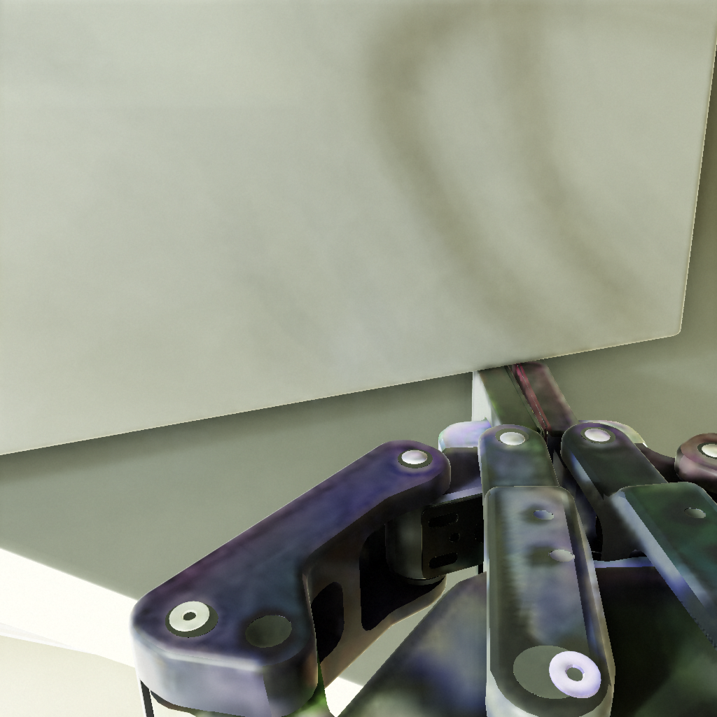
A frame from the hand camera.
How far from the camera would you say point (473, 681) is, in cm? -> 7.9
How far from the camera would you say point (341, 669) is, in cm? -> 11.0
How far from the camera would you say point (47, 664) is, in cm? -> 112.8
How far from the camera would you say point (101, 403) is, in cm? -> 14.2
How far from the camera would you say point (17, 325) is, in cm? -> 13.2
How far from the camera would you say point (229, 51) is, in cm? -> 12.2
